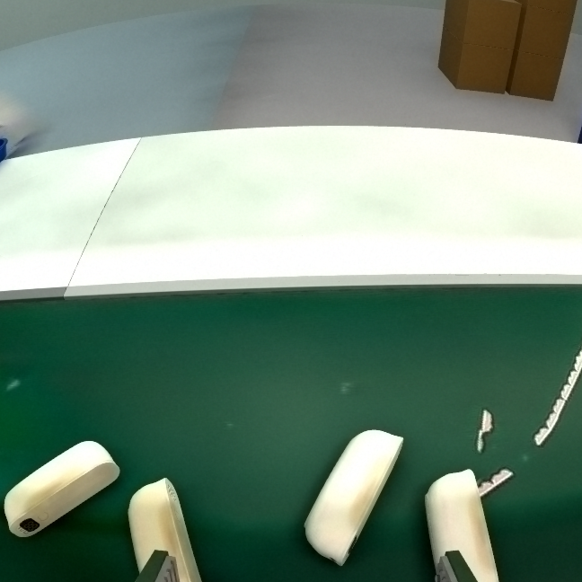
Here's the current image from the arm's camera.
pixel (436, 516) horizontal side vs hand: Right
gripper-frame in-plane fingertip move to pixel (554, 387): Right 0.245 m, down 0.019 m
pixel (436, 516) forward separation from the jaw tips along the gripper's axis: 0.150 m
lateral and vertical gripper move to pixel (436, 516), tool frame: Right 0.095 m, down 0.081 m
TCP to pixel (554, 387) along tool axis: 0.262 m
